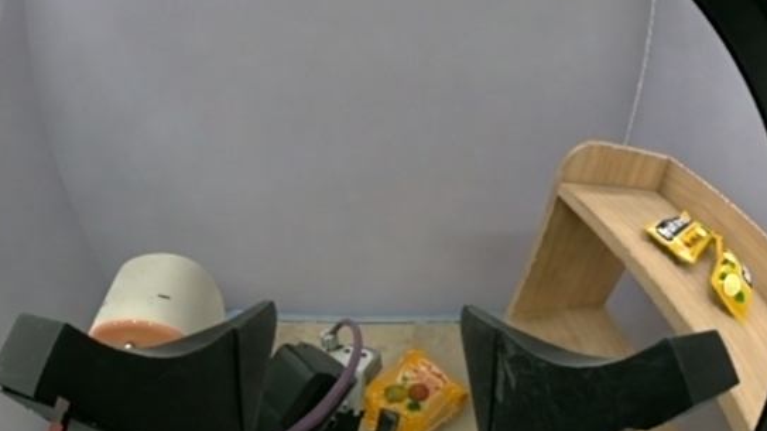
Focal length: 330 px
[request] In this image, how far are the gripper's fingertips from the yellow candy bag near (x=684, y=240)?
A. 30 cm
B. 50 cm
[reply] A
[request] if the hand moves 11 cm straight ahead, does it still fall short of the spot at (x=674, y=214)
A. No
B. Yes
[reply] B
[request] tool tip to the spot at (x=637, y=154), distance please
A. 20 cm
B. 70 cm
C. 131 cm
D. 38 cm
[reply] D
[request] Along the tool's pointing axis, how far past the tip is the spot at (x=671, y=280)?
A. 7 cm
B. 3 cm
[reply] B
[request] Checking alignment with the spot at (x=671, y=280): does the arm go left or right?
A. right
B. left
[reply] A
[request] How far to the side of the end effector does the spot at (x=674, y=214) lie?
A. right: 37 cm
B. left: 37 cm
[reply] A
